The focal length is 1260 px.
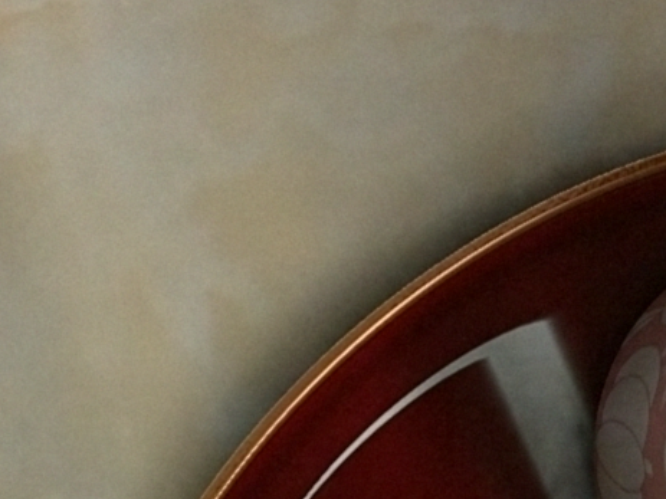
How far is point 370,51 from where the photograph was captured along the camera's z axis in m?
0.24

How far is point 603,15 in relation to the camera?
0.810 ft

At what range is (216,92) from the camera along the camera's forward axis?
0.24 metres

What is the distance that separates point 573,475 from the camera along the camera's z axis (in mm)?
239

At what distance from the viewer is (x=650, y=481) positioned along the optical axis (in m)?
0.20

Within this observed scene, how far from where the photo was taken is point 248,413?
237 mm

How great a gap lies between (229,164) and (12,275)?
1.82 inches

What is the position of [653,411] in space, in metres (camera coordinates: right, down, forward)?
(0.050, 0.026, 0.206)

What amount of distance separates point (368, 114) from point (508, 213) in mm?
32

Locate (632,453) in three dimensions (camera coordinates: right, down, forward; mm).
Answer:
(49, 34, 213)

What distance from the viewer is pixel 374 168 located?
0.792 ft

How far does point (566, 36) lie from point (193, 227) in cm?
8.0

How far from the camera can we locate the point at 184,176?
23.8cm

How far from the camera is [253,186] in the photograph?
0.24 m

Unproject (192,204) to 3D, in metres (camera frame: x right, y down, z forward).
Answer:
(-0.027, -0.008, 0.238)
